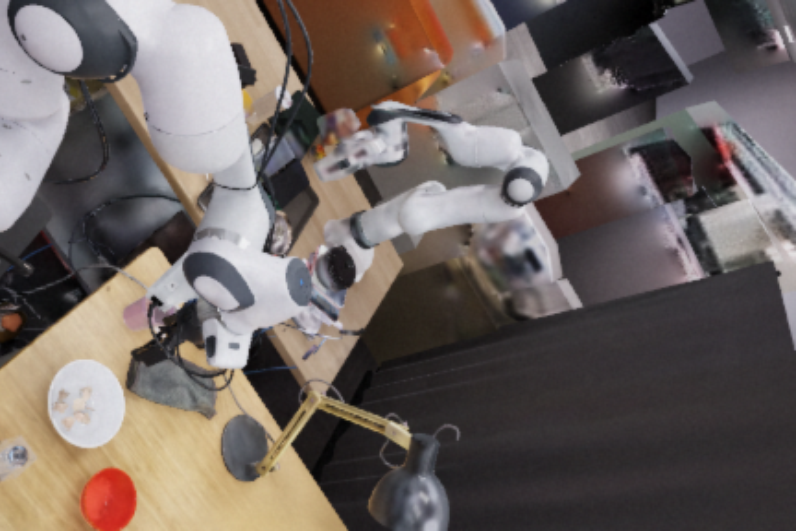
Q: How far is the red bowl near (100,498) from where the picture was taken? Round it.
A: 4 ft
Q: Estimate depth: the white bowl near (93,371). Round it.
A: 4 ft
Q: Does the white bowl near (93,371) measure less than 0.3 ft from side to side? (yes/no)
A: No
